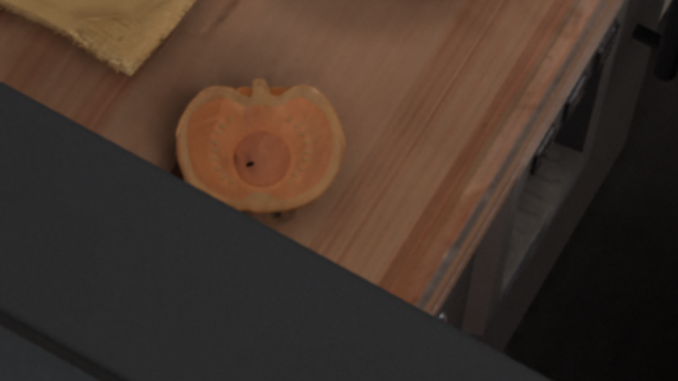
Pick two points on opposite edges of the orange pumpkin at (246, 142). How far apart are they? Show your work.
Physical size ≈ 6.2 cm
Edge pixels: (176, 132), (343, 158)
Size in the image = √((343 - 176)² + (158 - 132)²) = 169 px
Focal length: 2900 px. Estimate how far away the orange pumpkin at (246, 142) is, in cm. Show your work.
Distance = focal length × physical size / size in the image = 2900 × 6.2 / 169 = 106.4 cm
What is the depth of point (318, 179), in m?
1.07
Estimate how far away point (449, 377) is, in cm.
82.4
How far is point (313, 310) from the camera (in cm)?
83.0
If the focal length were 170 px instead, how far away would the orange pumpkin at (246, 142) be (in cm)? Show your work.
Distance = focal length × physical size / size in the image = 170 × 6.2 / 169 = 6.2 cm
